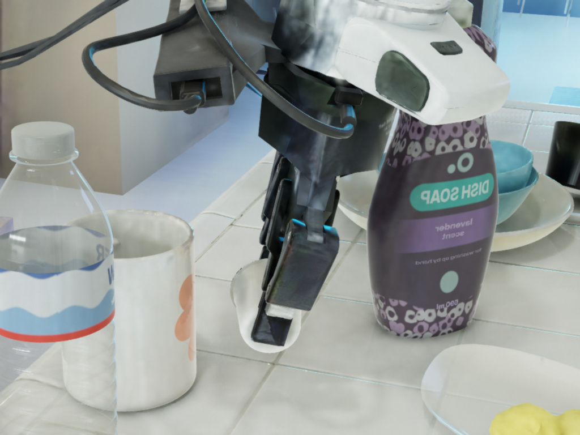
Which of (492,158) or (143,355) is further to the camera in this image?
(492,158)

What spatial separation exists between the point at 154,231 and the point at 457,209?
0.666 feet

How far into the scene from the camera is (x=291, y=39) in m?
0.52

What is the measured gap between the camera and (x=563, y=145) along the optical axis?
93.3 cm

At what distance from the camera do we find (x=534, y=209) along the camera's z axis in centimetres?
91.3

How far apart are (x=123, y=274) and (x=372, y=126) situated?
163mm

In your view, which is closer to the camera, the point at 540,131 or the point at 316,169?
the point at 316,169

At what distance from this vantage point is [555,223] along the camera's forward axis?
82.2cm

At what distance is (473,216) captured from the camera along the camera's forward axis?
68.1cm

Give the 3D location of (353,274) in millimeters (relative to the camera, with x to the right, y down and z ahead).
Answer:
(50, 45, 795)

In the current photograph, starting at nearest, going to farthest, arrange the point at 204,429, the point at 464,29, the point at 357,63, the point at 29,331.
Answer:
the point at 29,331 → the point at 357,63 → the point at 204,429 → the point at 464,29

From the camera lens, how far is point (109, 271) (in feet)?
1.60

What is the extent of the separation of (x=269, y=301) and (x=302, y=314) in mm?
167

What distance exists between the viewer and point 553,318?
0.73 metres

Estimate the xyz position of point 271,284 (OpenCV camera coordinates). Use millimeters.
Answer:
(-10, 37, 561)

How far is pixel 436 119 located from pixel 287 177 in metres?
0.13

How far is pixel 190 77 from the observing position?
47.5 cm
